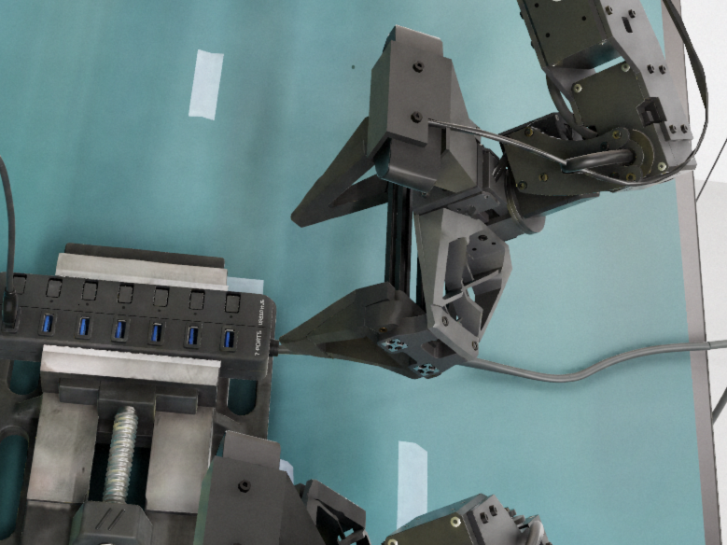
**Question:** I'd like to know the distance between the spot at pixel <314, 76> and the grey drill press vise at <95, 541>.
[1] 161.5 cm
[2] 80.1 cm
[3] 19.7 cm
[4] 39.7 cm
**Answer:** 4

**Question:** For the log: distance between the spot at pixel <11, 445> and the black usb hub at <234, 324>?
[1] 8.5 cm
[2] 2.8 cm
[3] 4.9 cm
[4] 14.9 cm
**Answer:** 4

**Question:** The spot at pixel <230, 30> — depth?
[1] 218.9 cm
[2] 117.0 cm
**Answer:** 2

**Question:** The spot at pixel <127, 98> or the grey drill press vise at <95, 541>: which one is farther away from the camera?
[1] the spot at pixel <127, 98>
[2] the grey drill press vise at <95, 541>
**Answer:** 1

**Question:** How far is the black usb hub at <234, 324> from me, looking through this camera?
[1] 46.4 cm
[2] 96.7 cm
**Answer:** 2

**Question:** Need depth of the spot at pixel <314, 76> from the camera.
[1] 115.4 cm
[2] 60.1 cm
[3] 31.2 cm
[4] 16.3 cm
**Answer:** 1

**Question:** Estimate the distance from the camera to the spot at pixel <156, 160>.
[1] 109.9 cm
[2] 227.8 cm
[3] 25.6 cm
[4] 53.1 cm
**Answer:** 1

